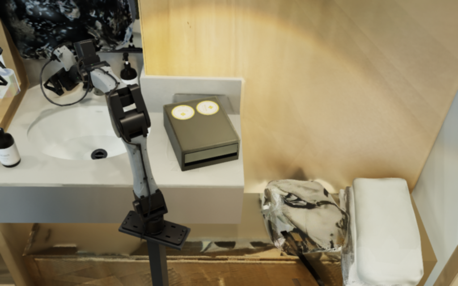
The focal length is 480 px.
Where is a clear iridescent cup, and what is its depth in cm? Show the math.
Location: (10, 75)
Opposite edges: (10, 68), (10, 96)
Size in pixels = 96 − 68 = 28 px
True size ≈ 9.9 cm
Distance = focal length × true size / size in pixels = 480 × 9.9 / 28 = 169.7 cm
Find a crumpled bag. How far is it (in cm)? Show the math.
Location: (301, 232)
Opposite edges: (266, 185), (338, 252)
Size in pixels = √((338 − 266)² + (252 − 185)²) = 98 px
True size ≈ 38.9 cm
Distance = focal length × true size / size in pixels = 480 × 38.9 / 98 = 190.5 cm
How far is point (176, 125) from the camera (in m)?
1.605
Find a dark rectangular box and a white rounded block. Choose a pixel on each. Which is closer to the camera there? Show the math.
Dark rectangular box: at (200, 132), depth ≈ 158.4 cm
White rounded block: at (388, 208), depth ≈ 188.9 cm
Comparison: 158.4 < 188.9
Closer to the camera: dark rectangular box
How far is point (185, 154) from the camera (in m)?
1.517
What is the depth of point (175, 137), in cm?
156.0
